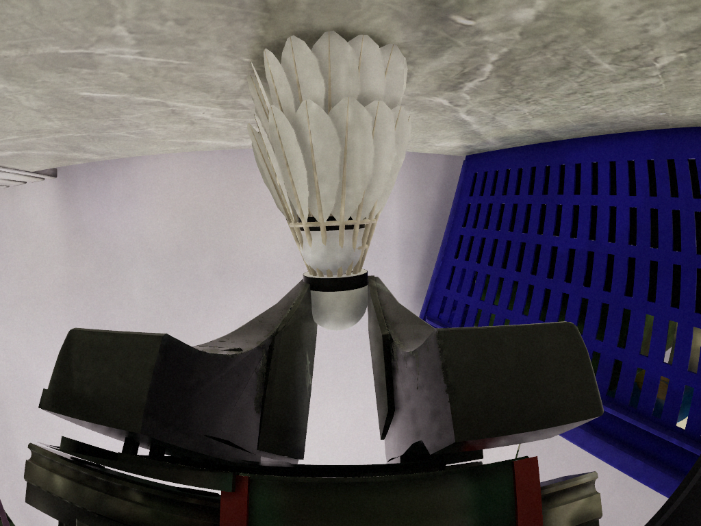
Is the blue basket at (452,285) on the left or right of the gripper as seen in the photo? -> right
From where this photo was taken, how far away is the blue basket at (452,285)? -> 367 millimetres
